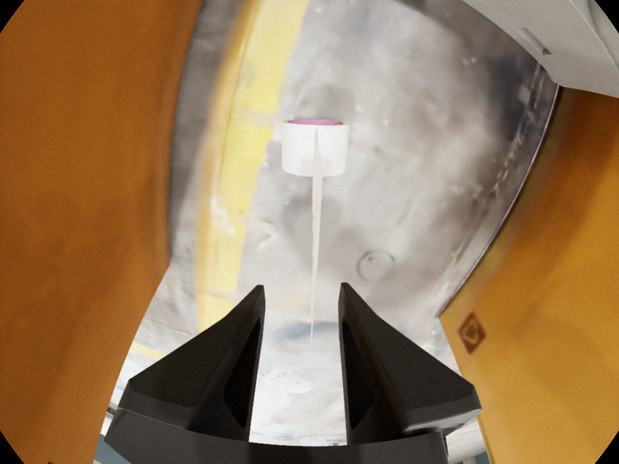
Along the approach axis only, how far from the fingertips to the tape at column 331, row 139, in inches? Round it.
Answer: 10 inches.
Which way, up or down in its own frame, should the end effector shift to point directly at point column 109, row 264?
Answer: Down.
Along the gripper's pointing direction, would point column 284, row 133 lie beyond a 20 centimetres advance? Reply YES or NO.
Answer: YES.
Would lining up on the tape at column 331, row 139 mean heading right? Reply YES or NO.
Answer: YES.
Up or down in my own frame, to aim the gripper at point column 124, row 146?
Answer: Up.
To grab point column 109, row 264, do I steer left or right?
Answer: Left.
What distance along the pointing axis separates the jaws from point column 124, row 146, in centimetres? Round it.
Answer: 19 centimetres.
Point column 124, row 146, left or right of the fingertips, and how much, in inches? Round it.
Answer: Left by 9 inches.
